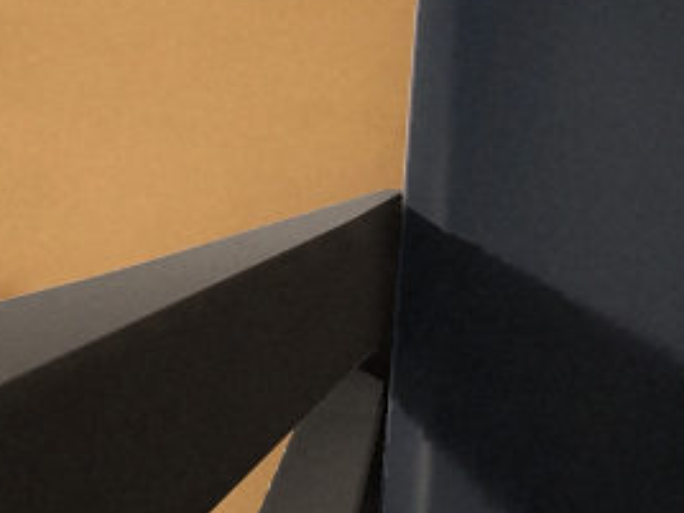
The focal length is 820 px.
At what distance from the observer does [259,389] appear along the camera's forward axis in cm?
4.3

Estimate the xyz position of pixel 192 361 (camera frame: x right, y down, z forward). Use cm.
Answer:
(-0.5, 0.4, 3.7)

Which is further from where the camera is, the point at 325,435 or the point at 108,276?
the point at 325,435

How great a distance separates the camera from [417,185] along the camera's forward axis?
63 mm

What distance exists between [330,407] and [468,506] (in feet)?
0.041

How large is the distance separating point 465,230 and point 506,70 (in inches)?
0.52

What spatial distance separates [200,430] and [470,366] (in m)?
0.025

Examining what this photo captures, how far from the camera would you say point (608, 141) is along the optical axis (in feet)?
0.192

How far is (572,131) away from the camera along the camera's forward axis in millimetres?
60

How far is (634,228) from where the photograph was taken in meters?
0.057

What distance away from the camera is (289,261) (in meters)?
0.045

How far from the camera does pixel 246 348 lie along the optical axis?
0.135 feet

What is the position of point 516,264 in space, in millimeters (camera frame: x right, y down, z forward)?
(13, 1, 59)

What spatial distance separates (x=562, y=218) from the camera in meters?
0.059

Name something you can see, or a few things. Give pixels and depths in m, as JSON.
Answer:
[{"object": "dark bar", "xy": [593, 67], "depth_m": 0.060}]
